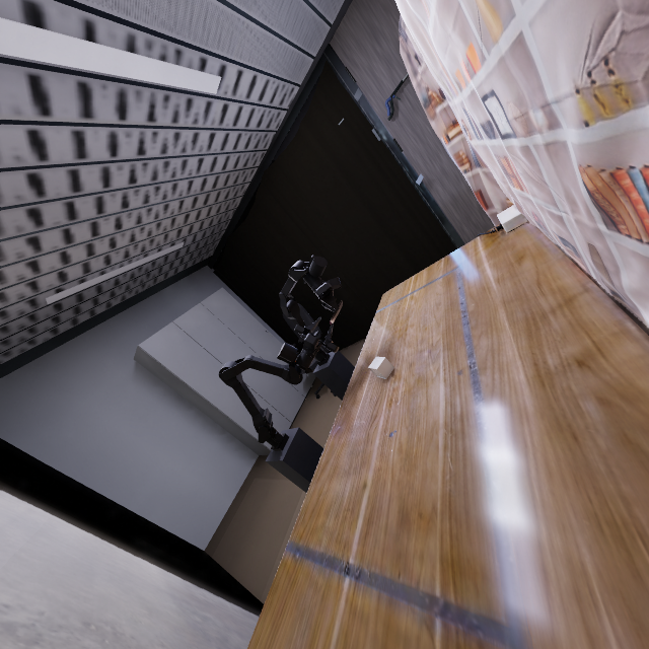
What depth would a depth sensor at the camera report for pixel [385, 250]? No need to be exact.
250 cm
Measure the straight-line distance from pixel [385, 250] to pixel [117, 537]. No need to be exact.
280 cm
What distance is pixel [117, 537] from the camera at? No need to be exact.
104 cm
